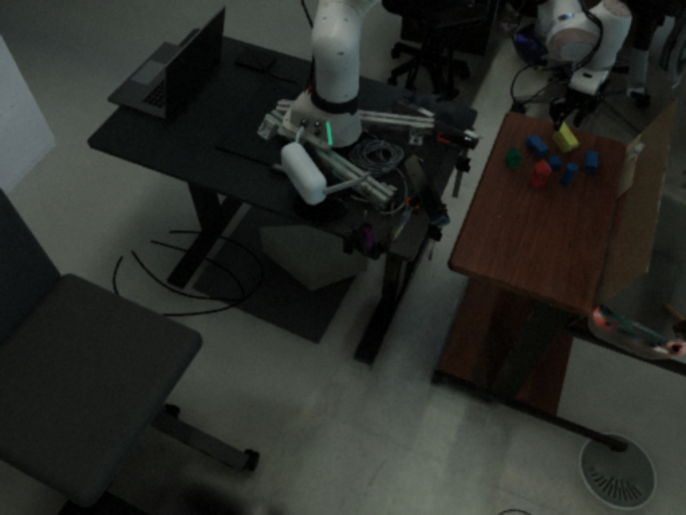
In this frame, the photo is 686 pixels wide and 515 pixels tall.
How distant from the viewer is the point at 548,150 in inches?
64.98

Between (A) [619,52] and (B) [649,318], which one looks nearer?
(B) [649,318]

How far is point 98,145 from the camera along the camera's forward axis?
1696mm

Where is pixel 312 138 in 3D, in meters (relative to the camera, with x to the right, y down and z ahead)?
(-0.083, -0.326, 1.627)

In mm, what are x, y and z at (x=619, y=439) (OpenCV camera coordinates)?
(906, 595, 1941)

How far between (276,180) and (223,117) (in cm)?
30.4

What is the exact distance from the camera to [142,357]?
5.124ft

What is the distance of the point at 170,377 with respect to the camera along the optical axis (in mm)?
1541

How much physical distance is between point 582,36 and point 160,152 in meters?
1.130

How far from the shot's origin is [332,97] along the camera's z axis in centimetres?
150.4

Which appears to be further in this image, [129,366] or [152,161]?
[152,161]

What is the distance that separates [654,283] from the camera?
1.562 meters

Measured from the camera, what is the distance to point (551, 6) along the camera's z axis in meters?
1.382

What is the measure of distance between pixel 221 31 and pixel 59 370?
1.075 m

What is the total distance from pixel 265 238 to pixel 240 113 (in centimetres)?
59.4

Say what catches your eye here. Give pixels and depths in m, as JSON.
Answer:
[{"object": "laptop", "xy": [168, 85], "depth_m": 1.634}, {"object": "cardboard panel", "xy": [618, 276], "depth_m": 1.355}, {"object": "chair", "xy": [56, 409], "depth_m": 1.478}, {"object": "coiled grey cable", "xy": [374, 166], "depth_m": 1.618}, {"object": "white rounded cylinder", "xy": [307, 160], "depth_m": 1.454}]

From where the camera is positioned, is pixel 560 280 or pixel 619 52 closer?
pixel 560 280

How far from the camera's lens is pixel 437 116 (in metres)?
1.775
